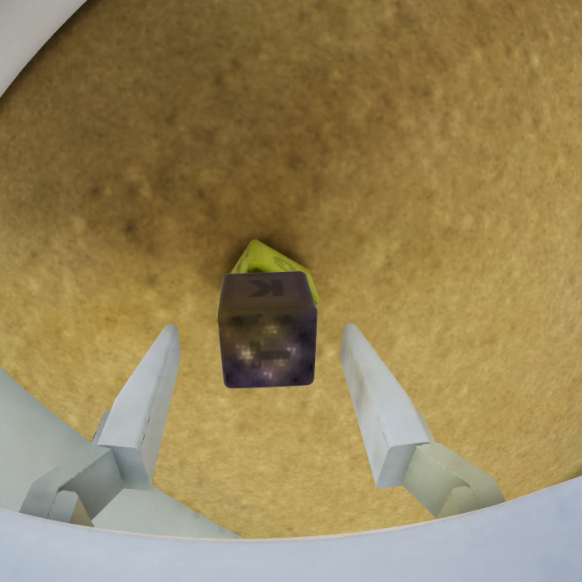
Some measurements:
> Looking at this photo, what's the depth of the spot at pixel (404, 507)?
12.1 inches.
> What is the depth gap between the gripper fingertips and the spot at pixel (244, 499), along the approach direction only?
2.3 inches.
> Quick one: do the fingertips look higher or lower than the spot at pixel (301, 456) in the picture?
Higher.
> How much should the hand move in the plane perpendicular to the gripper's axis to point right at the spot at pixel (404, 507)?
Right by 5.4 inches, then down by 9.2 inches.
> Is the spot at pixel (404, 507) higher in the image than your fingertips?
No.
